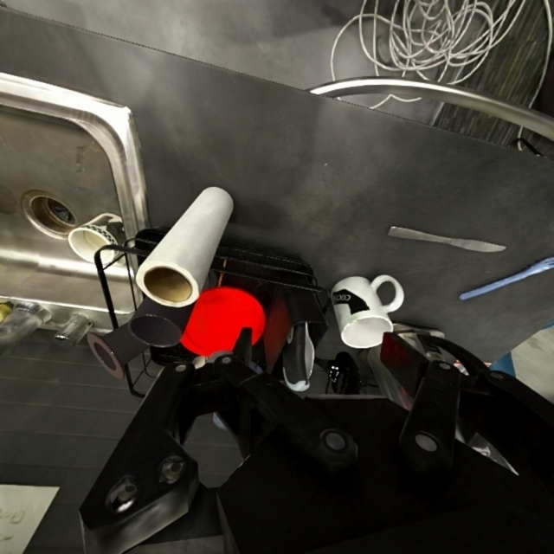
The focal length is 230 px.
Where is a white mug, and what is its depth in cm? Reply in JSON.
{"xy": [350, 299], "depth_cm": 40.7}
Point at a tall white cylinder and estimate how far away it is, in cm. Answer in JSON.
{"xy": [179, 271], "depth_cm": 18.8}
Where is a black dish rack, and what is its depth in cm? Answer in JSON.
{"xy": [223, 270], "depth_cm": 28.6}
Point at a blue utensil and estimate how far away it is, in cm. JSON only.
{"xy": [494, 286], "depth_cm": 45.6}
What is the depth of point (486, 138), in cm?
105.1
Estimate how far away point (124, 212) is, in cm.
36.9
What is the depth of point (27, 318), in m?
0.476
